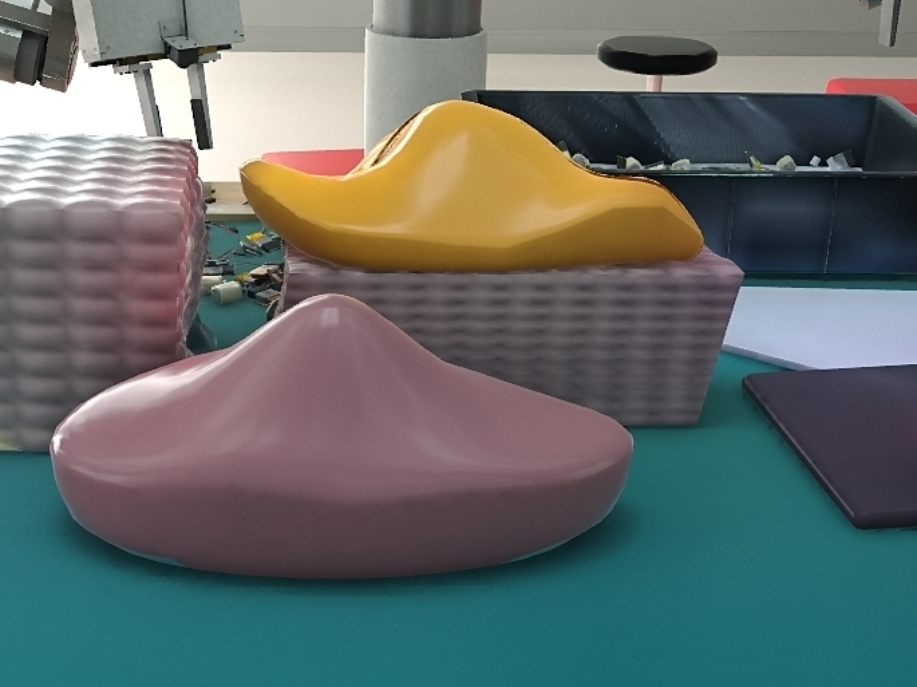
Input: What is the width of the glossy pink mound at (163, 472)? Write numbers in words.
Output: One hundred seventy-six millimetres.
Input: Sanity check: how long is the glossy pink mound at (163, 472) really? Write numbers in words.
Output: Three hundred seventy millimetres.
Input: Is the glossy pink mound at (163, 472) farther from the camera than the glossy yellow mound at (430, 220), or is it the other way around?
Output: The glossy yellow mound.
